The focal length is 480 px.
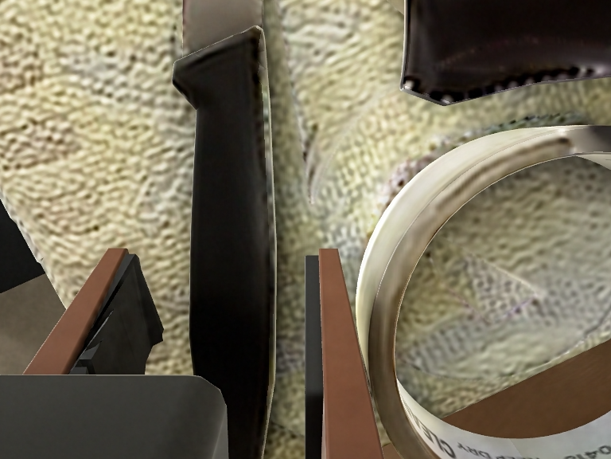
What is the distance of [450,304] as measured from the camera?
0.13 m

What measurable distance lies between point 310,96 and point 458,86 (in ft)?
0.13

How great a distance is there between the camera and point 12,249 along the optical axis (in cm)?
56.3

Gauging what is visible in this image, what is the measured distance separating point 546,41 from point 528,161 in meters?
0.02

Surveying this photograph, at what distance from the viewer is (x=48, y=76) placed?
0.391ft

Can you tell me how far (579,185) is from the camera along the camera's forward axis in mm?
125

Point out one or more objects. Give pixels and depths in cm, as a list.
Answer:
- black handled knife (244, 223): 11.5 cm
- clear tape roll (408, 226): 9.8 cm

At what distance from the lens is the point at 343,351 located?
81 millimetres

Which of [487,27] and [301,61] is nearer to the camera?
[487,27]

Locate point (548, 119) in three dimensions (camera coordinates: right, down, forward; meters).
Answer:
(0.062, -0.028, 0.122)

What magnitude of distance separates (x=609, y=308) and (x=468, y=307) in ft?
0.13

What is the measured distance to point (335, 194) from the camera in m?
0.12

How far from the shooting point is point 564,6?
0.10m

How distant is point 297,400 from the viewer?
0.444 ft

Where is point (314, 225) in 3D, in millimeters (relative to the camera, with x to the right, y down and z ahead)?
(2, -1, 126)

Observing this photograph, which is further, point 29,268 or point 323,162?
point 29,268

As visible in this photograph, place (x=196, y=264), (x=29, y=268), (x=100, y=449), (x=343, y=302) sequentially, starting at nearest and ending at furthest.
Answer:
(x=100, y=449) → (x=343, y=302) → (x=196, y=264) → (x=29, y=268)

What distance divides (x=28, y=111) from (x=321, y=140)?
75 millimetres
